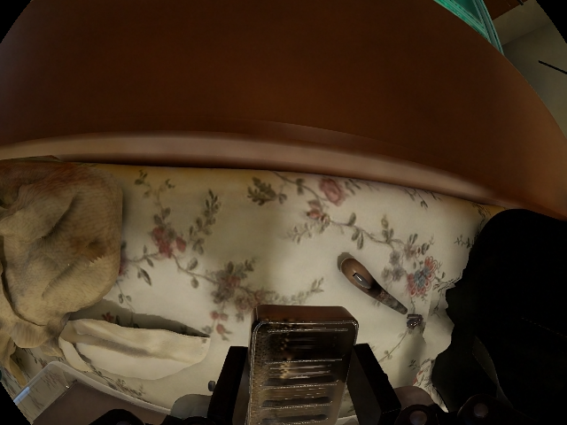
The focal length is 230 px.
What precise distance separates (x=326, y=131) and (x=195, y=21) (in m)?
0.032

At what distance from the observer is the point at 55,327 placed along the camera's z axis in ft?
0.367

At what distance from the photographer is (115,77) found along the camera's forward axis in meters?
0.028

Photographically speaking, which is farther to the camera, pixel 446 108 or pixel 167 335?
pixel 167 335

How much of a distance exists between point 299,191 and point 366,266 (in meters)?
0.083

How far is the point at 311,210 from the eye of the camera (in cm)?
17.2

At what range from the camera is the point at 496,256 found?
0.156 meters

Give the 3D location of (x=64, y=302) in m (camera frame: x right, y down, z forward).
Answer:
(-0.187, 0.077, 0.118)

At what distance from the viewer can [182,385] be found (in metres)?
0.153

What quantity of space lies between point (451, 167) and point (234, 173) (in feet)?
0.517

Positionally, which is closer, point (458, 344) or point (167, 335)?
point (167, 335)

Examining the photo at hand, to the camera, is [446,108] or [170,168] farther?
[170,168]

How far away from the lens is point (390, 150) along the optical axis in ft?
0.120

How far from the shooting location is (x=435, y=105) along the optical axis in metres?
0.037

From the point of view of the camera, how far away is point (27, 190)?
0.253 feet

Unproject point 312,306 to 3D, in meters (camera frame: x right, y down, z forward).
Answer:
(0.011, 0.036, 0.080)

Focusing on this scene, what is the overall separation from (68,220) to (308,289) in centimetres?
18.2
